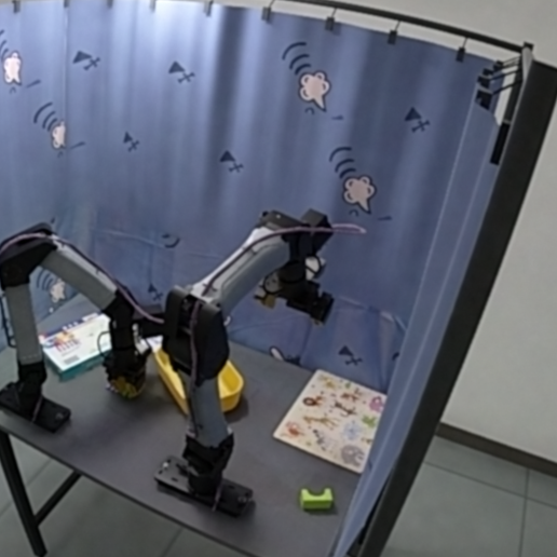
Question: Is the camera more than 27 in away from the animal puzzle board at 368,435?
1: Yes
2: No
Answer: 1

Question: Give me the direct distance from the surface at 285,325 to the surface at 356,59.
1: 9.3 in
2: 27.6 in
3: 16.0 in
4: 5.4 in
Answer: 2

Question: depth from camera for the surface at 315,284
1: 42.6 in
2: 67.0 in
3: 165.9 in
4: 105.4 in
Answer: 1

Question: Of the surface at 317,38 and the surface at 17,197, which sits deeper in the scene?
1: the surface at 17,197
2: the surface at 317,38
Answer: 1

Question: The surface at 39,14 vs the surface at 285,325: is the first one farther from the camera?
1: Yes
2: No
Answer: 2

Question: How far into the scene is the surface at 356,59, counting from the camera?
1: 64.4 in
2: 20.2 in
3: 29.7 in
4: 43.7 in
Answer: 4

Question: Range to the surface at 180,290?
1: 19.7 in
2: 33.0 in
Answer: 2

